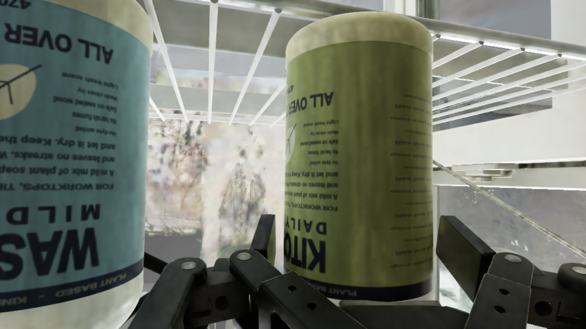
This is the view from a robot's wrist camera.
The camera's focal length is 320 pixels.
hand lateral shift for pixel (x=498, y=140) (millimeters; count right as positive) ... 168
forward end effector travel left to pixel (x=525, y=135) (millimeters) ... 131
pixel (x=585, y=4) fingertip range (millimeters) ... 258
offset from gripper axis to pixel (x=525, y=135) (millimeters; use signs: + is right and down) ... (175, -29)
